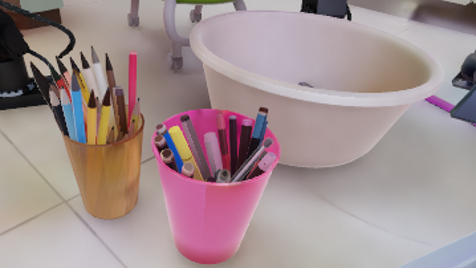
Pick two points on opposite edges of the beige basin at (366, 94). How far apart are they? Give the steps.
Real span ≈ 26.6 cm
Opposite edges: (205, 73), (408, 107)
Span in pixels = √((408 - 205)² + (107 - 73)²) = 206 px
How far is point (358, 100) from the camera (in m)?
0.37
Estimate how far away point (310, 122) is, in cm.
42.2
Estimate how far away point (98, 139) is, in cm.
32.5
